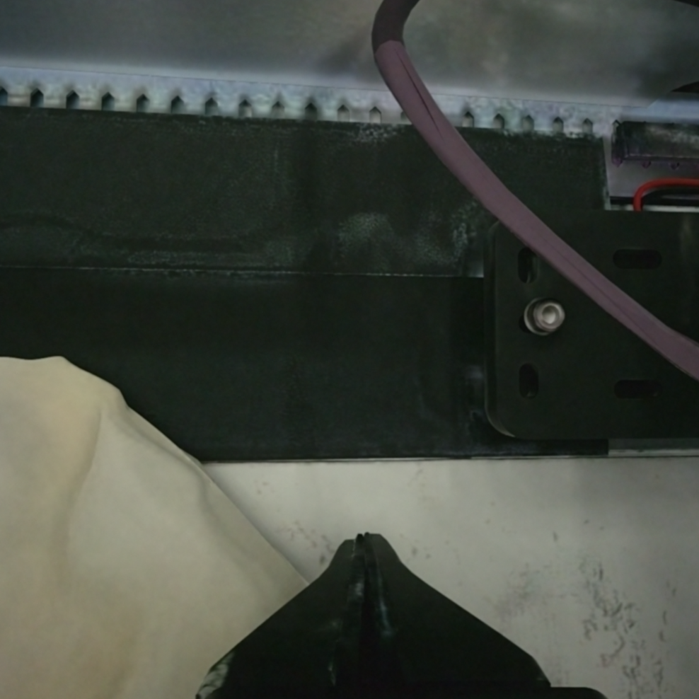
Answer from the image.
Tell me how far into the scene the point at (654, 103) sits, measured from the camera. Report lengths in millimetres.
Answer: 214 millimetres
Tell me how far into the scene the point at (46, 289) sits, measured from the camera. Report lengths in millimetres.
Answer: 186 millimetres
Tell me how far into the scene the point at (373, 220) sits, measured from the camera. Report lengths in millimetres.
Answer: 199 millimetres
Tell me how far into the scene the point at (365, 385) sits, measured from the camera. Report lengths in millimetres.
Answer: 197 millimetres
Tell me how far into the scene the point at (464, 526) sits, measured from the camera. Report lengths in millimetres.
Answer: 201 millimetres
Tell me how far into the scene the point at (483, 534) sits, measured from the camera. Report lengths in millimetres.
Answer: 202 millimetres
